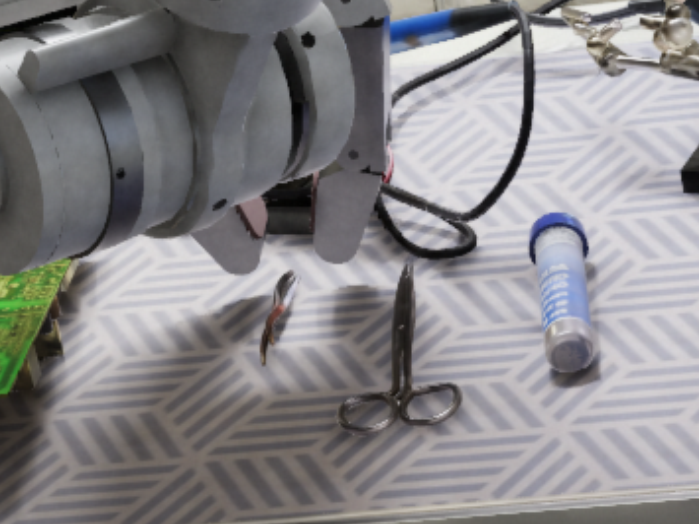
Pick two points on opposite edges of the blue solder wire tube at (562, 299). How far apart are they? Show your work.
True span: about 2.3 cm
Endpoints: (539, 301), (588, 297)
Span in pixels = sqrt((588 - 539)^2 + (301 - 297)^2) = 49 px
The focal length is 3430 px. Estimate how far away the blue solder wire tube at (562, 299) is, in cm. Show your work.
Depth = focal length * true span / span in pixels = 3430 * 2.3 / 49 = 161.0 cm
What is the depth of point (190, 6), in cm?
121.5
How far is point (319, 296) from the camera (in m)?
1.631
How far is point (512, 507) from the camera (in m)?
1.443
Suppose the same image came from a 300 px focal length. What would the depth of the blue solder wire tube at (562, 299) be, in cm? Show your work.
Depth = focal length * true span / span in pixels = 300 * 2.3 / 49 = 14.1 cm
